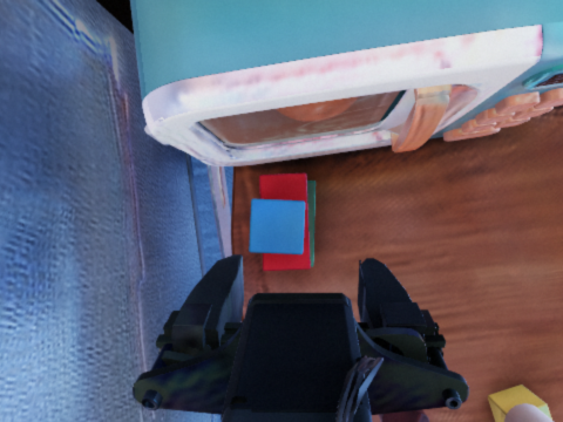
The blue cube at (270, 220): offset from the fingertips, in the hand frame, in cm?
Answer: Left 1.8 cm, up 1.5 cm, forward 3.3 cm.
Side of pixel (110, 269) with respect to the end effector: left or right?
Answer: Left.
Could you tell me how far to the left or right pixel (509, 308) is from the fingers, in cm?
Answer: Right 16.1 cm.
What's the forward offset of pixel (450, 104) from the fingertips along the tool axis, in cm?
Answer: ~5.6 cm.
Sideways adjustment for pixel (450, 104), in cm?
Answer: Right 8.0 cm.
